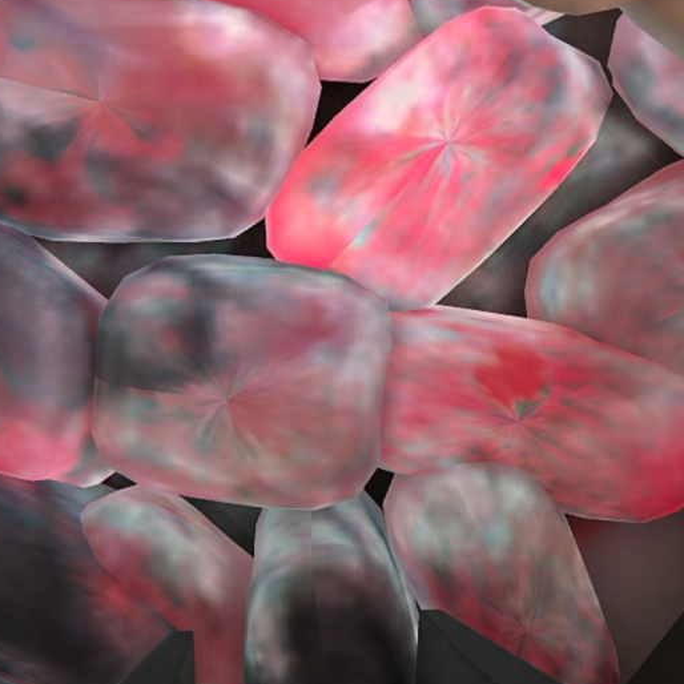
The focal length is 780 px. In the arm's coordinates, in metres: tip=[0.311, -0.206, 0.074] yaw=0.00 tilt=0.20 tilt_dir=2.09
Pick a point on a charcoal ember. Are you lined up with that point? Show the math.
Charcoal ember: at (497, 109)
Where the gripper would land: (306, 645)
Gap right in the image: about 0.028 m
Gap up in the image: about 0.075 m
Image right, in the arm's axes = (cos(yaw), sin(yaw)) = (cos(0.00), sin(0.00)) = (1.000, 0.000)
Image up, in the arm's axes = (-sin(yaw), cos(yaw)) = (0.000, 1.000)
Move = gap right * image right + gap up * image up = 0.028 * (1.000, 0.000) + 0.075 * (0.000, 1.000) = (0.028, 0.075) m
Goal = tip + move = (0.311, -0.206) + (0.028, 0.075) = (0.339, -0.131) m
Distance to move = sqrt(0.028^2 + 0.075^2) = 0.080 m
Lined up (within 0.02 m)? 0.080 >= 0.02, so no
